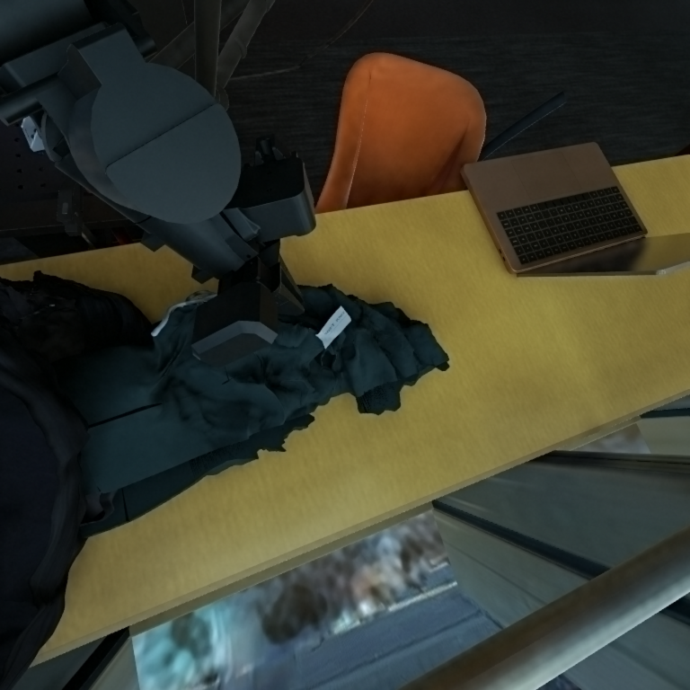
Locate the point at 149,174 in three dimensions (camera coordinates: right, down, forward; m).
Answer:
(-0.078, -0.068, 0.136)

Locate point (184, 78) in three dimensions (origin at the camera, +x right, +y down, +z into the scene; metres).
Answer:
(-0.064, -0.105, 0.134)

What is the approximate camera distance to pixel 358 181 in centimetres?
71.3

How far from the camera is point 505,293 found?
1.857 feet

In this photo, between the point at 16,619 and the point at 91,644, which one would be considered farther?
the point at 91,644

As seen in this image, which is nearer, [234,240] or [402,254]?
[234,240]

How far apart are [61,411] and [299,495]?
11.04 inches

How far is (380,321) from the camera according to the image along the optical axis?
1.398 ft

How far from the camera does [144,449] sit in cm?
31.9

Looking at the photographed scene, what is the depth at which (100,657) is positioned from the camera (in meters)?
0.48

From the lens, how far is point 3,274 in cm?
43.3

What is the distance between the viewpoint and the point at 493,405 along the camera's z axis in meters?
0.51

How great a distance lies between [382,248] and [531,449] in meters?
0.38

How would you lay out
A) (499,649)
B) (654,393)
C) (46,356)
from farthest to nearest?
1. (654,393)
2. (46,356)
3. (499,649)

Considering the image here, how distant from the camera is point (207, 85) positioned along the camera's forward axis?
0.29 meters

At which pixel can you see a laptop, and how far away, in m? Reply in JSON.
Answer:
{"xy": [586, 202], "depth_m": 0.638}

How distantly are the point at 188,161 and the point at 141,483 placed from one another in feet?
1.11

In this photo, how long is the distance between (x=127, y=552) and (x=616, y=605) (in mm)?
481
